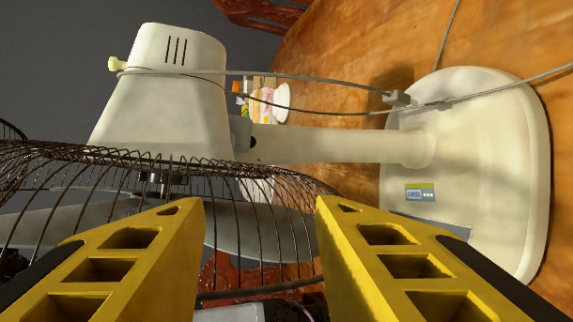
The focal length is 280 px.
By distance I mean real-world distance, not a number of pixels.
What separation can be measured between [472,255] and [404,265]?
1.3cm

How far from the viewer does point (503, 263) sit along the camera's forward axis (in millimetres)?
310

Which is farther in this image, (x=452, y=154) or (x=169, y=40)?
(x=452, y=154)

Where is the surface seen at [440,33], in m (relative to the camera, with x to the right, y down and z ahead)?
(0.219, -0.187, 0.425)

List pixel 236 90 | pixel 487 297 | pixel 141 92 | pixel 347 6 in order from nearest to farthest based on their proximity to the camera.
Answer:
pixel 487 297 < pixel 141 92 < pixel 347 6 < pixel 236 90

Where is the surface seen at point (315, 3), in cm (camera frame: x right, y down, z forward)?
(8.5, -49.4, 87.0)

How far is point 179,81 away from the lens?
268 millimetres

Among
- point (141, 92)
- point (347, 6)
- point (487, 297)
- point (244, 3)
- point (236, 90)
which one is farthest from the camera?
point (236, 90)

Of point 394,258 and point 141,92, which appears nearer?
point 394,258

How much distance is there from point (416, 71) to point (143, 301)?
505 mm

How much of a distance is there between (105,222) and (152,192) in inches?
6.18

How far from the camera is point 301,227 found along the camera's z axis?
0.993 feet

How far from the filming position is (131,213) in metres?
0.282

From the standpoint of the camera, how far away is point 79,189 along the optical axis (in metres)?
0.340

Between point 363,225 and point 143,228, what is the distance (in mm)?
55

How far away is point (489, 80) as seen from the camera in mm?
324

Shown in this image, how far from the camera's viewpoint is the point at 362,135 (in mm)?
361

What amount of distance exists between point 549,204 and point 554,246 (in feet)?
0.132

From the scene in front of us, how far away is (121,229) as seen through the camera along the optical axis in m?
0.068

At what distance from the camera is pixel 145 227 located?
0.229 ft

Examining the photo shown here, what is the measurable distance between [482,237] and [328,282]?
1.007 ft

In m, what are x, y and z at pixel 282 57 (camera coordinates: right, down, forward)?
(-0.023, -0.446, 1.196)

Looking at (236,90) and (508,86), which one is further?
(236,90)
